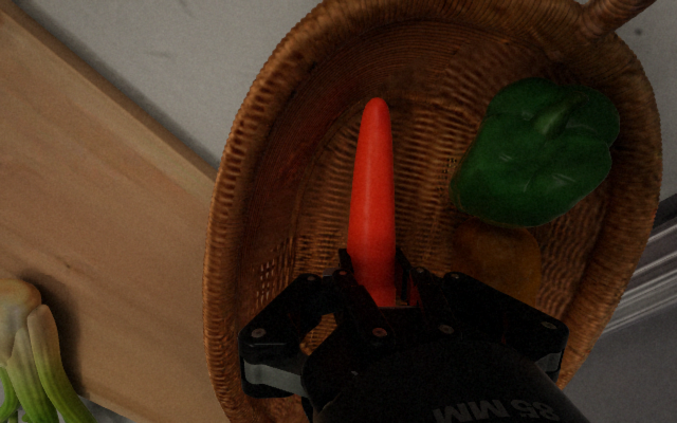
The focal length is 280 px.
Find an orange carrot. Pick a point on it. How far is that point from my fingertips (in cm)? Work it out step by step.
Where the fingertips would meet: at (369, 261), depth ≈ 20.8 cm
Orange carrot: at (376, 222), depth ≈ 17.5 cm
Forward = object depth - fingertip depth = 17.5 - 20.8 = -3.3 cm
Right of the fingertips ≈ 0.1 cm
Down from the fingertips ≈ -3.0 cm
Total distance = √(forward² + right² + down²) = √((-3.3)² + 0.1² + (-3.0)²) = 4.5 cm
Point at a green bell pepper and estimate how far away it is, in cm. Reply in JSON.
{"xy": [538, 165], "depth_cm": 13.8}
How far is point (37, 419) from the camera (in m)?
0.318
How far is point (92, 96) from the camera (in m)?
0.194
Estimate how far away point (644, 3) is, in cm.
10.7
